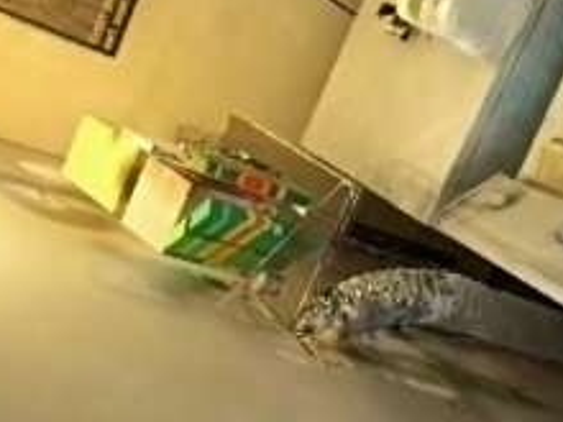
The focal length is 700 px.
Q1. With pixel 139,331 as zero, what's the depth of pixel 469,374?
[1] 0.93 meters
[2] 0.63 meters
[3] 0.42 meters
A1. 3

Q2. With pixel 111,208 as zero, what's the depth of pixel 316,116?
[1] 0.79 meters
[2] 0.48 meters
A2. 2

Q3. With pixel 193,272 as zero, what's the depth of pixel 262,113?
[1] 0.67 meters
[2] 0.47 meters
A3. 1

